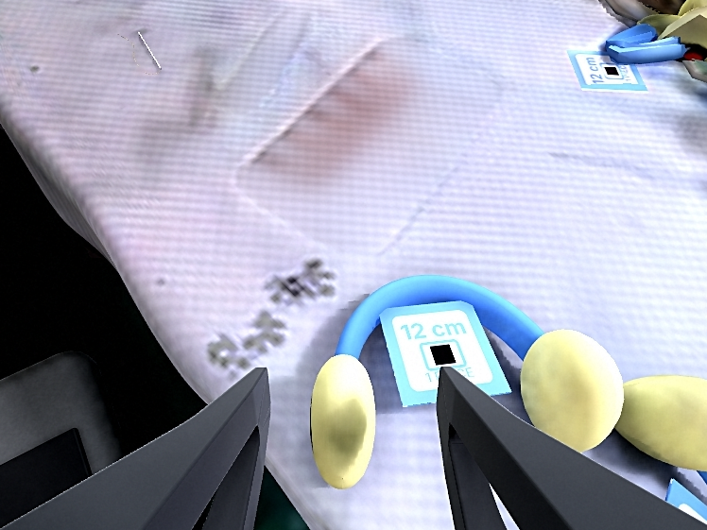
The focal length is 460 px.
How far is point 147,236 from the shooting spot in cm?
22.6

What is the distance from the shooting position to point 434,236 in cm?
23.9

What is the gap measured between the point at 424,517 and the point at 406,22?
12.19 inches

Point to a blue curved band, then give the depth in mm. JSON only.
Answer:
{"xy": [427, 341], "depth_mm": 189}

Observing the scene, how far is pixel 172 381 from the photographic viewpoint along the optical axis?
2.890 feet

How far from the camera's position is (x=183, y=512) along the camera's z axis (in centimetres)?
6.4

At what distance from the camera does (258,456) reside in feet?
0.347

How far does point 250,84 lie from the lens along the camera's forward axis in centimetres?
28.6

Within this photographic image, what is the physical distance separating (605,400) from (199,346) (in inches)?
6.22

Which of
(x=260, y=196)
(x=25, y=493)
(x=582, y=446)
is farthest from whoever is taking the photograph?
(x=25, y=493)

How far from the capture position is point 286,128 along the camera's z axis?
269 mm

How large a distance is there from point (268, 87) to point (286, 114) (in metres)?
0.026

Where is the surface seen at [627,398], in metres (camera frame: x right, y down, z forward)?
(0.104, 0.051, 0.178)

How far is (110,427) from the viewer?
0.674 m

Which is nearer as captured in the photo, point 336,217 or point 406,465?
point 406,465

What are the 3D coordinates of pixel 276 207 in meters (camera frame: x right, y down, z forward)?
(-0.040, -0.030, 0.241)

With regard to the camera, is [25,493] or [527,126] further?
[25,493]

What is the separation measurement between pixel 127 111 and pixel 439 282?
0.204m
